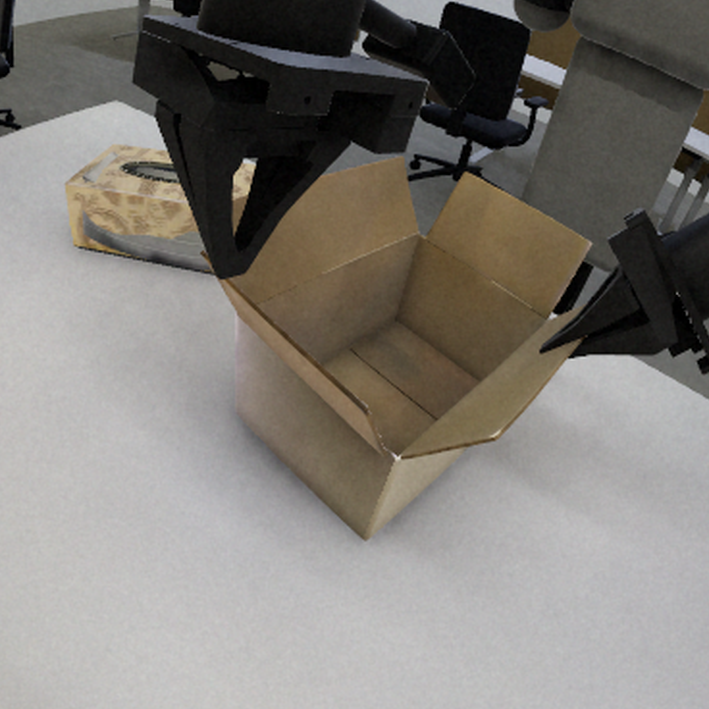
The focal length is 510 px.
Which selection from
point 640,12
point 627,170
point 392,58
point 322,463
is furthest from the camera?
point 627,170

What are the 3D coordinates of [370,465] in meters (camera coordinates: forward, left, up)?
(0.306, -0.009, -0.068)

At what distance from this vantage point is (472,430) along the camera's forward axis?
25.2 cm

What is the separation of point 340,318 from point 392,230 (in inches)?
3.64

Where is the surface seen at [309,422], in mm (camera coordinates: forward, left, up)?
(339, 30, -46)

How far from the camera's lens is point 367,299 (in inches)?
18.64

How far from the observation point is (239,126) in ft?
0.480

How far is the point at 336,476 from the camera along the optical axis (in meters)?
0.346

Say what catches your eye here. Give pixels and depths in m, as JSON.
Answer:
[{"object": "beige patterned tissue box", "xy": [130, 205], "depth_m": 0.503}, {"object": "brown cardboard box", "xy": [347, 361], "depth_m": 0.492}]

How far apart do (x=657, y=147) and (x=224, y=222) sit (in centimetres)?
53.7

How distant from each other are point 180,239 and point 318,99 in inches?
17.56

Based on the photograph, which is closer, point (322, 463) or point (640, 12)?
point (322, 463)

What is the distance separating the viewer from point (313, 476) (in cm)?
37.3

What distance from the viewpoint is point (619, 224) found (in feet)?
1.853

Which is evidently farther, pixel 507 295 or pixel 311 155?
pixel 507 295

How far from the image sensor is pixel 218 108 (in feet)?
0.451

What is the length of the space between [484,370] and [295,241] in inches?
8.95

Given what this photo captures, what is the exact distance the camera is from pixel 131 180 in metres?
0.513
